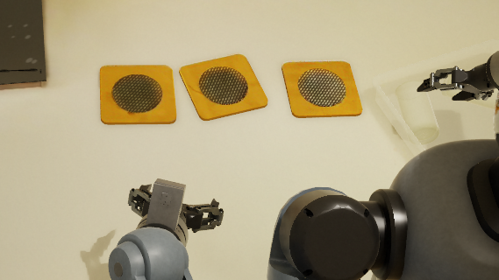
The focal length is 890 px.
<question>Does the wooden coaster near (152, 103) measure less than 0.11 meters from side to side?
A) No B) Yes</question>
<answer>A</answer>
